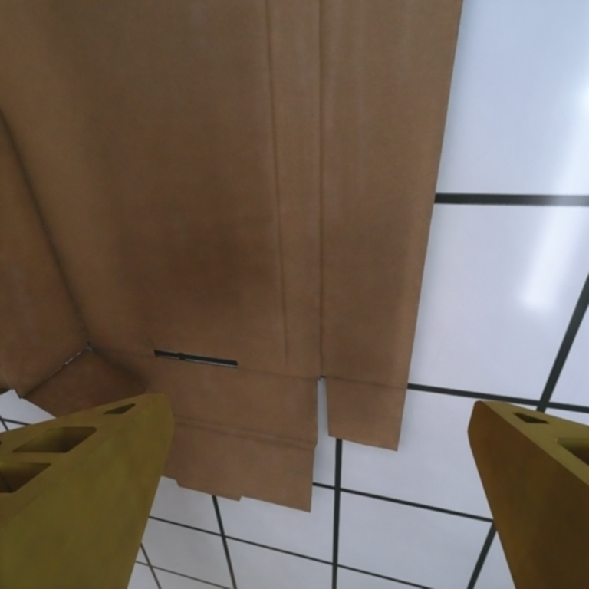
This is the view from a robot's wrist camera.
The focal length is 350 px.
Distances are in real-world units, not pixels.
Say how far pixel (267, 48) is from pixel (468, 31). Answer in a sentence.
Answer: That's roughly 7.0 cm.
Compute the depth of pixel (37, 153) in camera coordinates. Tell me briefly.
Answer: 17.4 cm.
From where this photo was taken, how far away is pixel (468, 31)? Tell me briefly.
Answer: Somewhere near 11.6 cm.
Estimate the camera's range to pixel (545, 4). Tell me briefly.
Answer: Depth: 10.9 cm.
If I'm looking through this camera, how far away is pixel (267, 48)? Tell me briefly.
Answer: About 13.0 cm.
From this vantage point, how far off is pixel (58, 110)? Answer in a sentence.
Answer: Pixel (58, 110) sits about 16.1 cm away.
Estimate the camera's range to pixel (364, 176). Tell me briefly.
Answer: About 14.1 cm from the camera.
